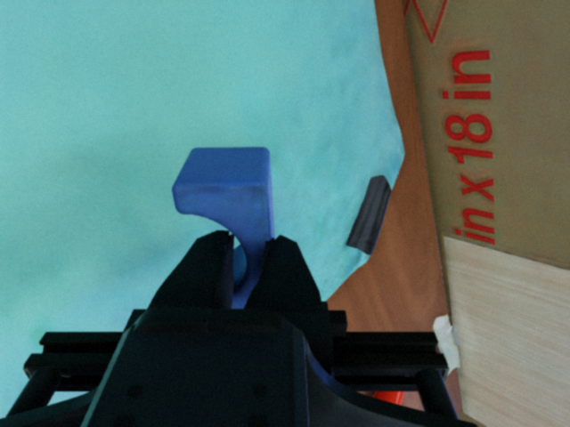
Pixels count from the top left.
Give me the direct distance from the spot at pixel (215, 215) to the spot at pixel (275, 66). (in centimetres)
10.1 cm.
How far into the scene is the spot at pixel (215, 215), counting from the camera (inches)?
4.5 in.
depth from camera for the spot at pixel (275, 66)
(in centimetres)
18.3 cm.
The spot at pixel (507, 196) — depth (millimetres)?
254 mm.
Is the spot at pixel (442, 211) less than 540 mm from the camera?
Yes.
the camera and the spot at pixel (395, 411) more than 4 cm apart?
Yes.
